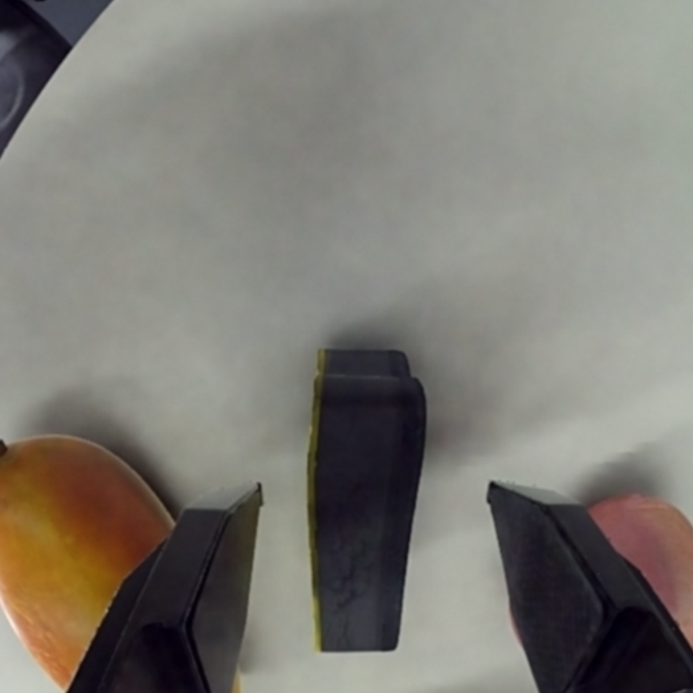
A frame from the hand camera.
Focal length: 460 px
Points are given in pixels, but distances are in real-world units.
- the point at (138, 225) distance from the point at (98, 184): 16 mm
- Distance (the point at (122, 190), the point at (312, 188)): 47 mm
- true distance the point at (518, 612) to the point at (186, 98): 132 mm
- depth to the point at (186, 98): 95 mm
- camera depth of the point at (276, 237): 103 mm
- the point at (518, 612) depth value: 70 mm
